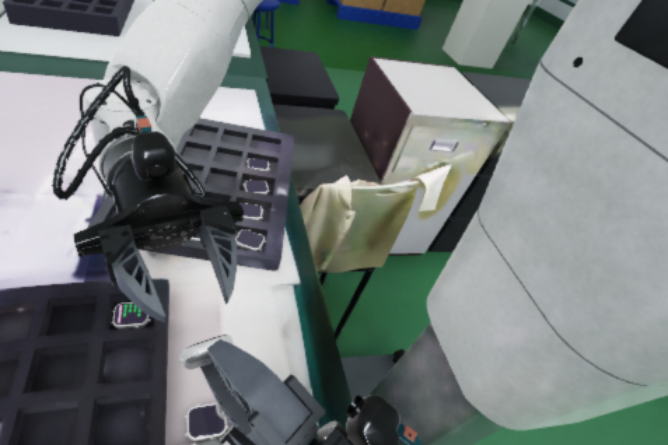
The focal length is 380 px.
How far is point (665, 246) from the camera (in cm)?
17.4
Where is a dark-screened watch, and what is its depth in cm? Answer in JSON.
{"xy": [203, 421], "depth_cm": 44.0}
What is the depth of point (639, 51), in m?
0.18
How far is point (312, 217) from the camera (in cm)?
85.9
